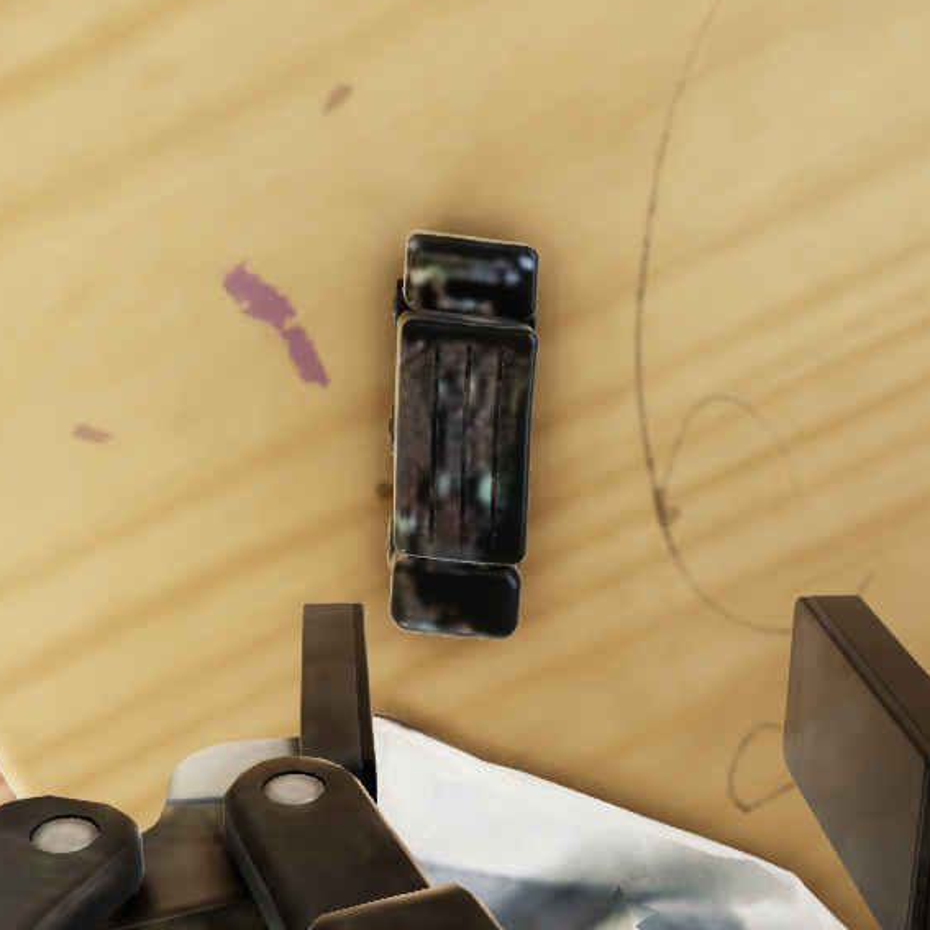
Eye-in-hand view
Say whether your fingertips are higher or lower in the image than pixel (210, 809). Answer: Higher
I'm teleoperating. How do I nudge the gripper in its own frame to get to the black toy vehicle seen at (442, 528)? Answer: Left 0.009 metres, down 0.012 metres and forward 0.075 metres
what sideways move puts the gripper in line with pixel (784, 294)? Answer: Right 0.053 metres
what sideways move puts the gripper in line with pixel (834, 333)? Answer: Right 0.062 metres
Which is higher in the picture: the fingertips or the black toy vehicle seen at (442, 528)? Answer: The black toy vehicle seen at (442, 528)
